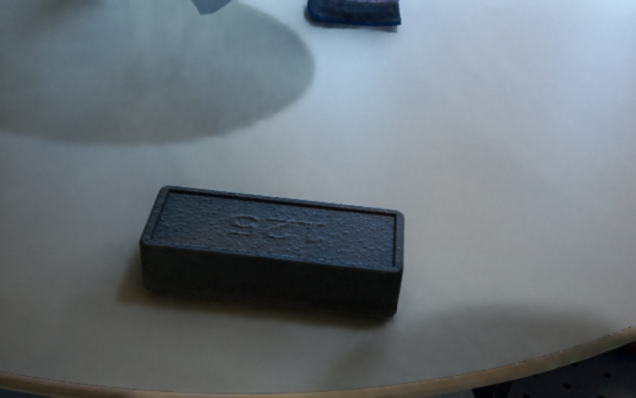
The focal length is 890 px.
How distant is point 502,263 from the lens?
469 millimetres

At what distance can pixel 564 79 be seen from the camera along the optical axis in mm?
638

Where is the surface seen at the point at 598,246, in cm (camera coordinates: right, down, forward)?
(15.3, 2.6, 48.6)

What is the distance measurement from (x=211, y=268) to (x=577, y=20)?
0.436 meters

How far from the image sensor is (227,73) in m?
0.613

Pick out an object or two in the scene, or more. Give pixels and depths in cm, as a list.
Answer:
- black rectangular block [193, 233]: 42.6 cm

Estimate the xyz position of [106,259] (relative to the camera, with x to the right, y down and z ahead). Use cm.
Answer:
(-10.7, 3.0, 45.1)

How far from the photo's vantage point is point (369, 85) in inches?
24.11

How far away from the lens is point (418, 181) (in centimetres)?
52.4

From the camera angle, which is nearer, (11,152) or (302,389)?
(302,389)

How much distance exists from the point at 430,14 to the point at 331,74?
13.5 cm

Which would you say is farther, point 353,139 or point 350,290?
point 353,139

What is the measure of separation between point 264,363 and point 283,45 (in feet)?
1.023

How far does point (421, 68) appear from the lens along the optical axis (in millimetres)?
637

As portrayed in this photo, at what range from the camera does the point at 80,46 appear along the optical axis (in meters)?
0.630

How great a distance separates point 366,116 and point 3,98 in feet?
0.763

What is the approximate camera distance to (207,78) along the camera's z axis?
605 mm

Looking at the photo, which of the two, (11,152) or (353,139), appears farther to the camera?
(353,139)
